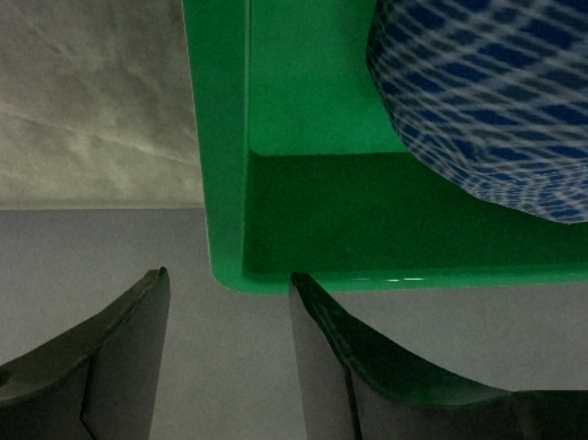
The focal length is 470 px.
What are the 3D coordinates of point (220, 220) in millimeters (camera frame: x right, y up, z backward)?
(-21, 0, -135)

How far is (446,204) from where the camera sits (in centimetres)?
19.8

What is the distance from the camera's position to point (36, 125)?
178 millimetres

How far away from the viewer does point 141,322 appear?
112 millimetres

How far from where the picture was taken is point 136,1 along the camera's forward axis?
14.2 centimetres

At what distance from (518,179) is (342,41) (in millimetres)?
70

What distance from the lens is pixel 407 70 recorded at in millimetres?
131

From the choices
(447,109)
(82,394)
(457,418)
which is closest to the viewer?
(457,418)

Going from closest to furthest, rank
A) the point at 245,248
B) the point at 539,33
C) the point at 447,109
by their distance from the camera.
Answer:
the point at 539,33 < the point at 447,109 < the point at 245,248

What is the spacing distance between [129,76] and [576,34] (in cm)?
13.3

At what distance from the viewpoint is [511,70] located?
0.116 m

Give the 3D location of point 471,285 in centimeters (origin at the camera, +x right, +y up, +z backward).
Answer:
(6.9, -2.6, -19.1)

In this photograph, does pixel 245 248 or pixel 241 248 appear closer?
pixel 241 248

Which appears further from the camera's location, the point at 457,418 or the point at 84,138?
the point at 84,138

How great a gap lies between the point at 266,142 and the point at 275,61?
40 millimetres

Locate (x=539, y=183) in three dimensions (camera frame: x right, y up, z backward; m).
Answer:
(0.072, 0.011, -0.144)

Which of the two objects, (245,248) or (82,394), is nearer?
(82,394)

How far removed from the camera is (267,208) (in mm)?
189

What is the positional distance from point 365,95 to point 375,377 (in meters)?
0.127

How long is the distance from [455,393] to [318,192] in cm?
13.6

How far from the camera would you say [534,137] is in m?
0.124

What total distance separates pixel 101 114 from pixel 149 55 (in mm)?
35

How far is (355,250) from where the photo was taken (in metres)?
0.184
